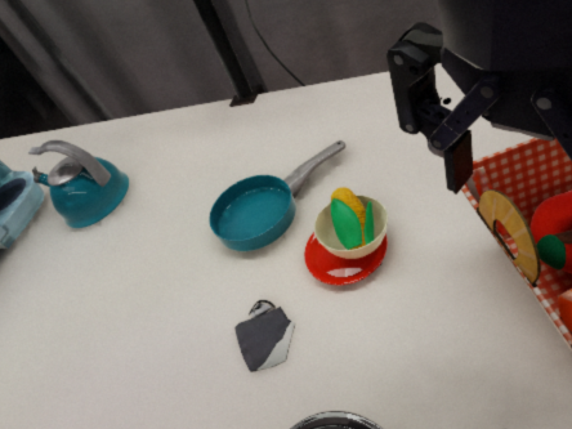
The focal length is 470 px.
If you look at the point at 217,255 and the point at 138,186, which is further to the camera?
the point at 138,186

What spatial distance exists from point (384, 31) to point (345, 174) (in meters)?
0.798

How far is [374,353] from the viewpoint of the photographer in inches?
17.50

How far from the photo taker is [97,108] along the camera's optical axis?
70.76 inches

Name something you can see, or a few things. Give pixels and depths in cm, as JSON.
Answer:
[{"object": "toy corn", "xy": [351, 231], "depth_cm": 48.5}, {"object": "flat dark gray scrap", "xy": [263, 338], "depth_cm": 49.6}, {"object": "teal toy kettle", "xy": [83, 191], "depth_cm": 72.5}, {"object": "kettle lid", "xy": [59, 171], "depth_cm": 73.6}]

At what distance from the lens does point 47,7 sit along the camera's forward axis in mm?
1437

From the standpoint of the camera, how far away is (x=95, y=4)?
1.418 m

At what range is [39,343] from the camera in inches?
24.55

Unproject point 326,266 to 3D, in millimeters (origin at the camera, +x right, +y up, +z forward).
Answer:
(46, -58, 525)

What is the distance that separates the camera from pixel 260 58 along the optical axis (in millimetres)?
1393

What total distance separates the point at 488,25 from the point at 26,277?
75.6cm

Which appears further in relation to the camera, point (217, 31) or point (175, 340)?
point (217, 31)

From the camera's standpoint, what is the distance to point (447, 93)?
0.641m

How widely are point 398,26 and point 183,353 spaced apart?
1050mm

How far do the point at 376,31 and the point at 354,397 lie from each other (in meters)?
1.076

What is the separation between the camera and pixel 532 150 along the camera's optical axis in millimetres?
411

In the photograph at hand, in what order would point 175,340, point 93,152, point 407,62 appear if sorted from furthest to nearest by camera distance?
point 93,152
point 175,340
point 407,62

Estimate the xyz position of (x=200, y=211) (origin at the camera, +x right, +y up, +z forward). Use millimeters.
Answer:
(-124, 4, 675)
